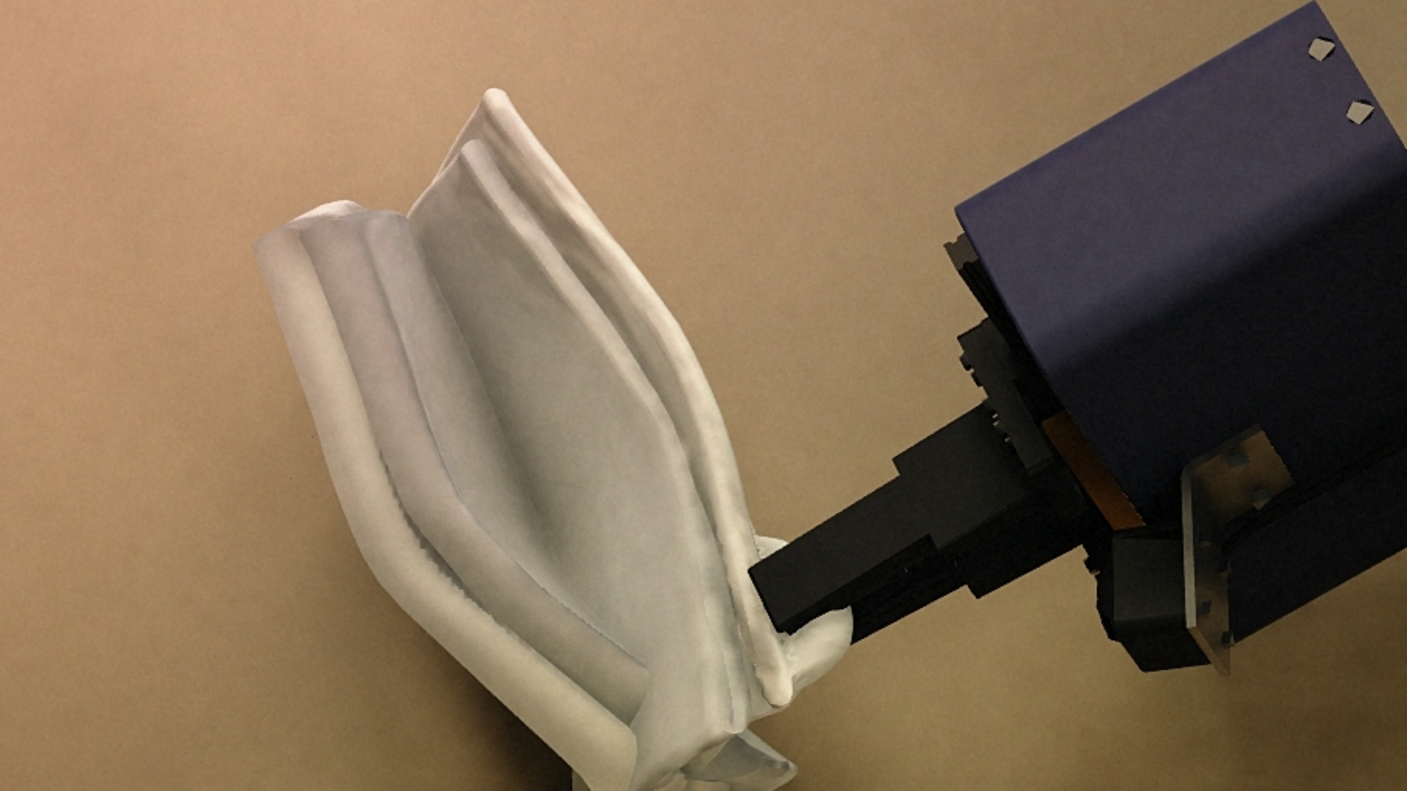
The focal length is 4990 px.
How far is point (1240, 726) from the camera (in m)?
1.131
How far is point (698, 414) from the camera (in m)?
1.062
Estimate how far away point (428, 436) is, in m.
1.063
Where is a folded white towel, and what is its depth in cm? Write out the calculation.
Position in the image: (610, 492)
Endpoints: (390, 595), (710, 389)
Span in the image = sqrt((710 - 390)^2 + (595 - 389)^2) = 381 px
True span: about 8.2 cm
Distance = focal length * true span / span in the image = 4990 * 8.2 / 381 = 107.4 cm
